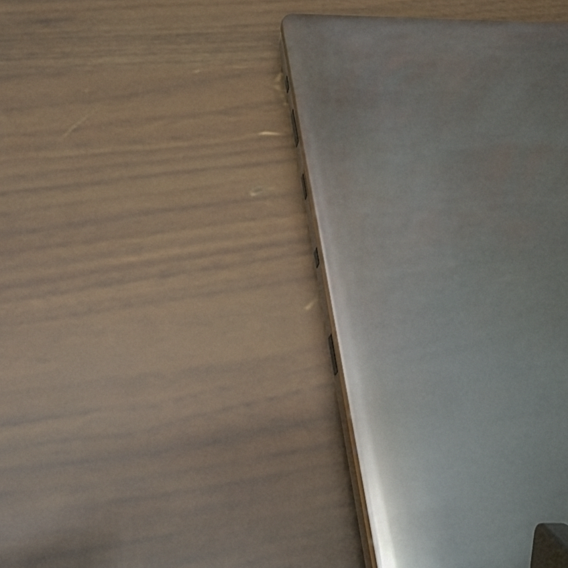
Between the surface at (208,222) and the surface at (501,434), what's closest to the camera?
A: the surface at (208,222) B: the surface at (501,434)
Answer: B
is the surface at (209,496) nearer to camera compared to the surface at (400,8)
A: Yes B: No
Answer: A
Depth reading at the surface at (79,77)?
A: 3.5 in B: 5.5 in C: 8.6 in D: 2.2 in
Answer: C
In this photo, does the surface at (350,137) lie less than 3 in from the point the shot was taken from?
A: Yes B: No
Answer: B
